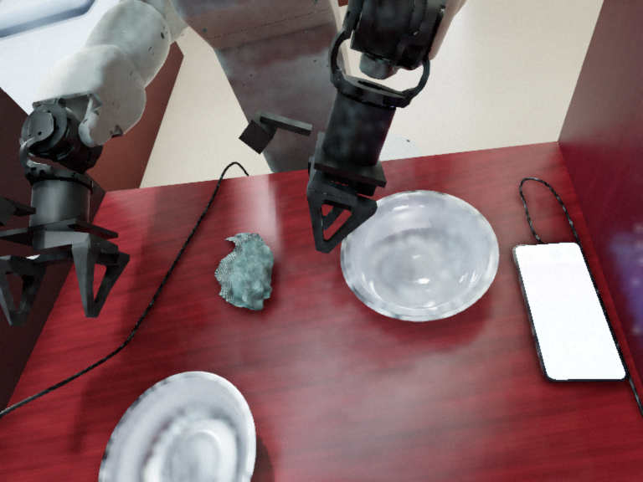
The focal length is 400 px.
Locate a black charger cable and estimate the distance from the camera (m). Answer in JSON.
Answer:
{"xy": [117, 350], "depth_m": 0.511}

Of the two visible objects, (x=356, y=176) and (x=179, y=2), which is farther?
(x=179, y=2)

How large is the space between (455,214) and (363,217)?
0.616 feet

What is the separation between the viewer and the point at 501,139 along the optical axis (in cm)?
161.1

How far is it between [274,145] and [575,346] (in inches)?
21.79

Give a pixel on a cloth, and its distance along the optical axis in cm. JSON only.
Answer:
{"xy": [242, 268], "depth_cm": 56.8}

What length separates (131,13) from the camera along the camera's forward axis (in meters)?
0.611

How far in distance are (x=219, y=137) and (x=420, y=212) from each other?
172.9cm

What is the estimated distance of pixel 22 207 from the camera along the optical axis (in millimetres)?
403

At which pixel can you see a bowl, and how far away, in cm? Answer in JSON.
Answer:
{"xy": [342, 246], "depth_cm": 51.0}

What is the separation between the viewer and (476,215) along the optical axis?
0.486 m

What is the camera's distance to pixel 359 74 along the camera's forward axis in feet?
6.829

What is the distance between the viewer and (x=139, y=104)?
1.874 feet

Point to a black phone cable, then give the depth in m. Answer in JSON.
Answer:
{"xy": [573, 228], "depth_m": 0.498}

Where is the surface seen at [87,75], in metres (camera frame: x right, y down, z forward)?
(-0.292, -0.206, 0.495)

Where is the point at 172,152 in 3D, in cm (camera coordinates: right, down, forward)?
(-77.8, -46.3, 207.6)

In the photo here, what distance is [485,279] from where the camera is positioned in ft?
1.438

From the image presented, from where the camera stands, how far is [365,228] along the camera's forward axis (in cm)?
52.7

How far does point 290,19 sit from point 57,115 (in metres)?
0.311

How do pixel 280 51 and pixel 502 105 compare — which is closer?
pixel 280 51

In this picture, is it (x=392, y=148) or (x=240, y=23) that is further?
(x=392, y=148)
